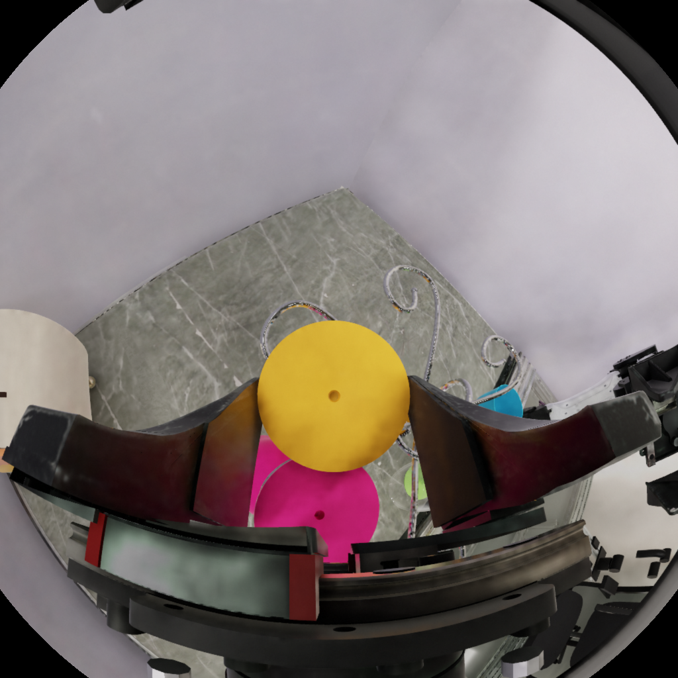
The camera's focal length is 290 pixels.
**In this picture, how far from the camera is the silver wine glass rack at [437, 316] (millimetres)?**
237 millimetres

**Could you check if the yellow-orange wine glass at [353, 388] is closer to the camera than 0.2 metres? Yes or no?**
Yes

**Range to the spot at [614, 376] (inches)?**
16.2 inches

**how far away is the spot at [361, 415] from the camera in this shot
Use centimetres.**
13.9 centimetres

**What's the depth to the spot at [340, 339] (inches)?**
5.7 inches

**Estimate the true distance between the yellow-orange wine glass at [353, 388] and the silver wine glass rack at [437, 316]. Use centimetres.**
13.0 centimetres

